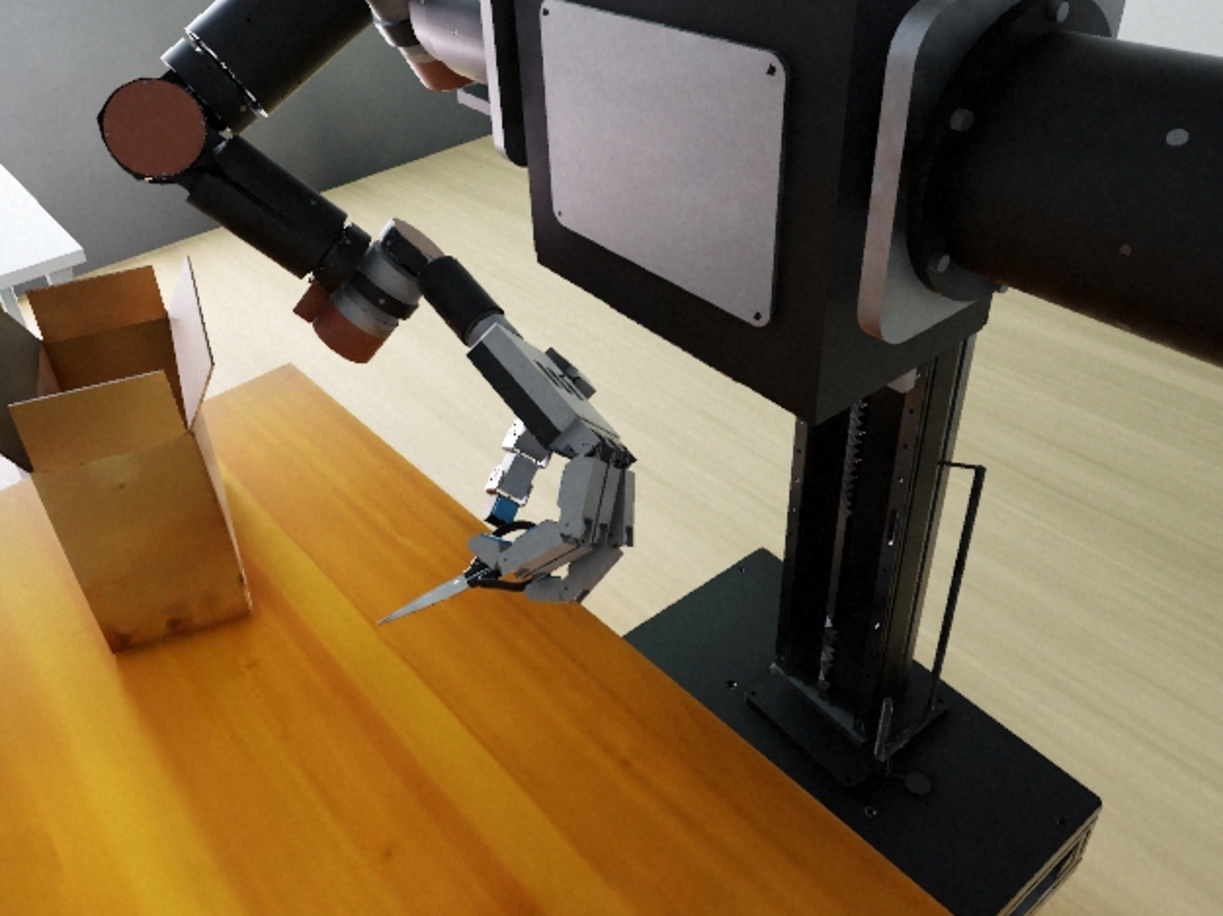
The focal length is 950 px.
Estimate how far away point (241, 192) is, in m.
0.835
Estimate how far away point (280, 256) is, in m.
0.866
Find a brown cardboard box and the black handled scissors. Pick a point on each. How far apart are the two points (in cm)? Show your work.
Brown cardboard box: at (127, 385), depth ≈ 76.1 cm
Black handled scissors: at (479, 579), depth ≈ 81.2 cm
Gap in the image plane ≈ 32.5 cm
Depth gap = 81.2 - 76.1 = 5.1 cm
Straight-line distance = √(gap in the image plane² + depth gap²) = √(32.5² + 5.1²) = 32.9 cm
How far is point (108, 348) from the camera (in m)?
0.967
